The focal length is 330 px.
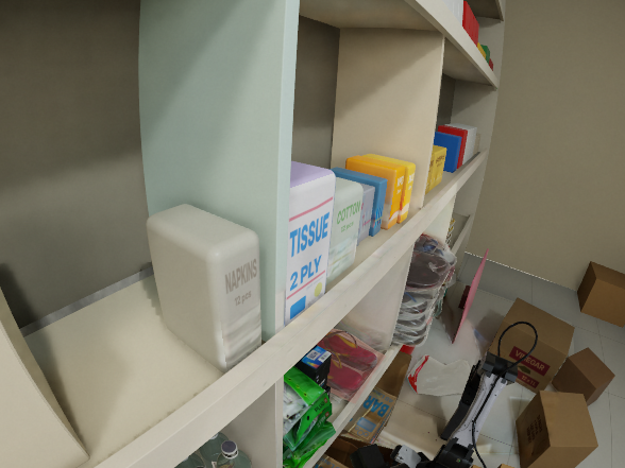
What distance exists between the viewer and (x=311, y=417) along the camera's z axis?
1.799 feet

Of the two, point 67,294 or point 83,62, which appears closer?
point 83,62

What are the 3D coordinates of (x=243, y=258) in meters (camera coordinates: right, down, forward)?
(-0.059, 0.021, 0.284)

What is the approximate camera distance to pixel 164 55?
32.3 cm

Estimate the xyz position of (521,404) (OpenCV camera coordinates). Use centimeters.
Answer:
(102.8, 83.4, 126.3)

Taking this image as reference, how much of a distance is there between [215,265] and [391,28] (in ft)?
2.16

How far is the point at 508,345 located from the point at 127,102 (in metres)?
1.77

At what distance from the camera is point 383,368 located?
878 millimetres

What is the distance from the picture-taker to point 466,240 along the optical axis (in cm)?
215.8

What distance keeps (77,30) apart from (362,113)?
2.031 feet

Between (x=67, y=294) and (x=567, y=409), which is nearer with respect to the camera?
(x=67, y=294)

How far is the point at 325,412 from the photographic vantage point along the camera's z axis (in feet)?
2.09

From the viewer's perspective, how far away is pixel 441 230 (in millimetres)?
1249

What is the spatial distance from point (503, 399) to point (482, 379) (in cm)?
96.1

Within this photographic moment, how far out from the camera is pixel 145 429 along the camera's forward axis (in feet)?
0.81

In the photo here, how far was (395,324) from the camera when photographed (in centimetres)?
91.4

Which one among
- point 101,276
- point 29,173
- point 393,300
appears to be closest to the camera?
point 29,173
